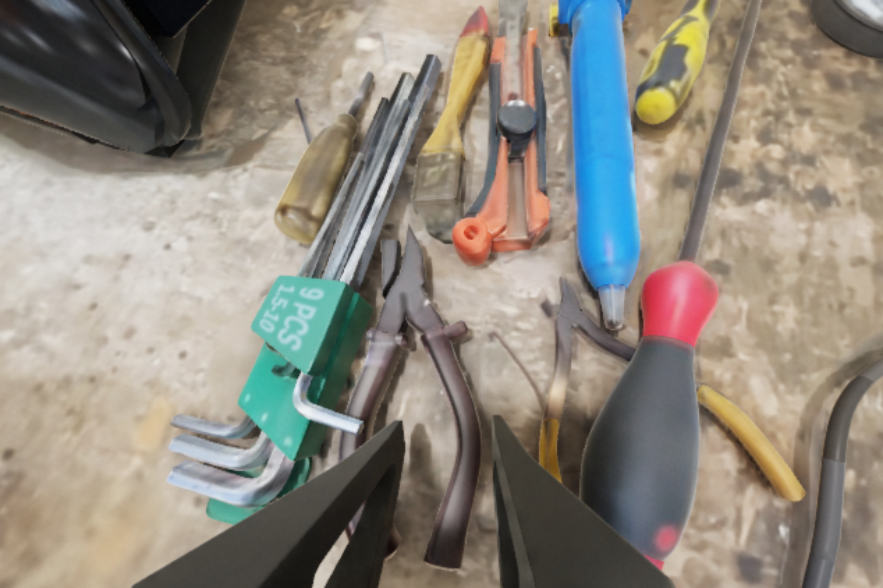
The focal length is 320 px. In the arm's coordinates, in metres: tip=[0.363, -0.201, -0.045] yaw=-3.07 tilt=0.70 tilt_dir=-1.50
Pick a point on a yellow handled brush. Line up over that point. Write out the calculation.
Yellow handled brush: at (439, 188)
Spot straight below the gripper: (451, 429)
Error right in the picture: about -0.007 m
Error up in the picture: about 0.110 m
Picture right, in the arm's axes = (cos(yaw), sin(yaw)) = (cos(-3.07), sin(-3.07)) = (-0.997, -0.072)
Picture up, in the arm's axes = (-sin(yaw), cos(yaw)) = (0.072, -0.997)
Move = error right * picture right + error up * picture up = -0.007 * (-0.997, -0.072) + 0.110 * (0.072, -0.997) = (0.015, -0.109) m
New position = tip + move = (0.363, -0.201) + (0.015, -0.109) = (0.378, -0.310) m
Distance to move = sqrt(0.015^2 + (-0.109)^2) = 0.110 m
Already lined up (within 0.02 m)? 0.110 >= 0.02, so no
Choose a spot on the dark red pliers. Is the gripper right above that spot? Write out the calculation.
Dark red pliers: at (372, 378)
Spot straight below the gripper: (451, 429)
Error right in the picture: about -0.030 m
Error up in the picture: about 0.020 m
Picture right, in the arm's axes = (cos(yaw), sin(yaw)) = (cos(-3.07), sin(-3.07)) = (-0.997, -0.072)
Picture up, in the arm's axes = (-sin(yaw), cos(yaw)) = (0.072, -0.997)
Move = error right * picture right + error up * picture up = -0.030 * (-0.997, -0.072) + 0.020 * (0.072, -0.997) = (0.031, -0.018) m
New position = tip + move = (0.363, -0.201) + (0.031, -0.018) = (0.394, -0.219) m
Distance to move = sqrt(0.031^2 + (-0.018)^2) = 0.036 m
Lined up (within 0.02 m)? 0.036 >= 0.02, so no
